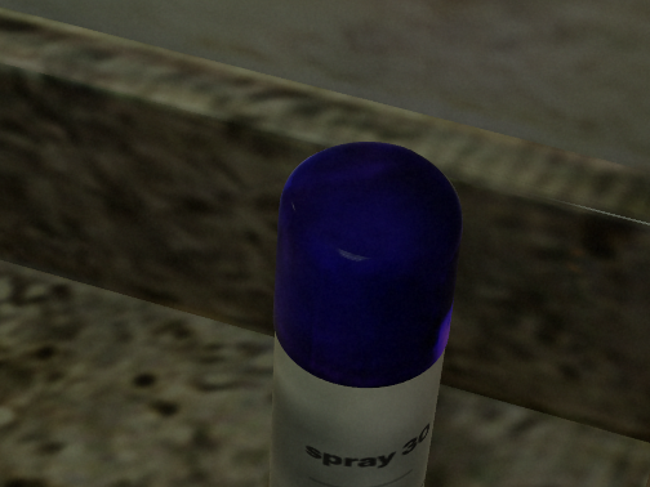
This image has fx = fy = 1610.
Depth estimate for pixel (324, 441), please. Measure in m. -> 0.334 meters
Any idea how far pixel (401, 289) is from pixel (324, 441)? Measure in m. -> 0.049 meters
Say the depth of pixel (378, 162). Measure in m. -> 0.314 meters
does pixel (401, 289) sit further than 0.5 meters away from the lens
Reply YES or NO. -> NO
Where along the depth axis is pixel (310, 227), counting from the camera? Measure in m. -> 0.301 meters
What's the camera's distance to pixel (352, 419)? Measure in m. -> 0.327 meters
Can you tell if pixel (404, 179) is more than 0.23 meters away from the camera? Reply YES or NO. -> YES
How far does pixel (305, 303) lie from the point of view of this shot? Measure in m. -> 0.310 meters
